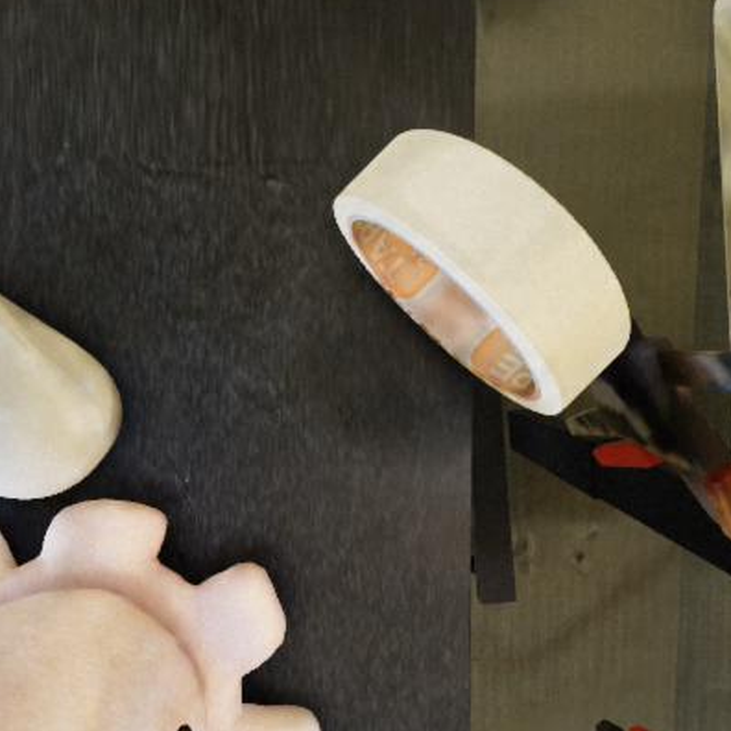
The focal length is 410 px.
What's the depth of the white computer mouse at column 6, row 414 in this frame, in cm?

14.1 cm

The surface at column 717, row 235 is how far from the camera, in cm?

92.4 cm

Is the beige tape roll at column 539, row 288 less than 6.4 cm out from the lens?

no

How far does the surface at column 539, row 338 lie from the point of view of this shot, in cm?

9.0 cm

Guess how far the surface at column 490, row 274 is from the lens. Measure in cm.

8.6 cm

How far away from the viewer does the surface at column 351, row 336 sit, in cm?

17.8 cm

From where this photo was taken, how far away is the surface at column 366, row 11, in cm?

17.3 cm

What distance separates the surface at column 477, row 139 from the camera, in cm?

89.6 cm

